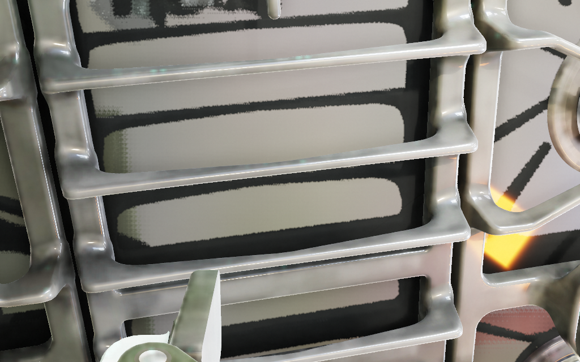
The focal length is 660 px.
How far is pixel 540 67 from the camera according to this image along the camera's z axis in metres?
0.38

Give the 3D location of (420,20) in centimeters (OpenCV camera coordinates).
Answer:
(7.0, -8.6, 35.1)

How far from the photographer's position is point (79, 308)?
35.8 centimetres

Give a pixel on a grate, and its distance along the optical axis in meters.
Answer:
(112, 285), 0.316 meters

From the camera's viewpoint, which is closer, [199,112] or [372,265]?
[199,112]

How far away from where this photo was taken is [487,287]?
0.40 m

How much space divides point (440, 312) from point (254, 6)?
205 mm

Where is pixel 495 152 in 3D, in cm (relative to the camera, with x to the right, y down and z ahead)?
(12.3, -1.7, 39.3)

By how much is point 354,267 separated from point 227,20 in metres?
0.15

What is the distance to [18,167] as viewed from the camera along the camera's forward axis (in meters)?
0.31

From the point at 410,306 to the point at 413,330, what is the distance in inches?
2.04

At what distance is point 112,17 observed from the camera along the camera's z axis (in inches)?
12.54

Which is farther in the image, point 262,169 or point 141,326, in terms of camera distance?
point 141,326

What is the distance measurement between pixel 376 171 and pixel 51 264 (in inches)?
7.27

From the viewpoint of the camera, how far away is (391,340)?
36.9 centimetres

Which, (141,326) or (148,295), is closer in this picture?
(148,295)

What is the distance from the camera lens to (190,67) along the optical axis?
286 millimetres

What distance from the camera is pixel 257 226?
0.38 metres
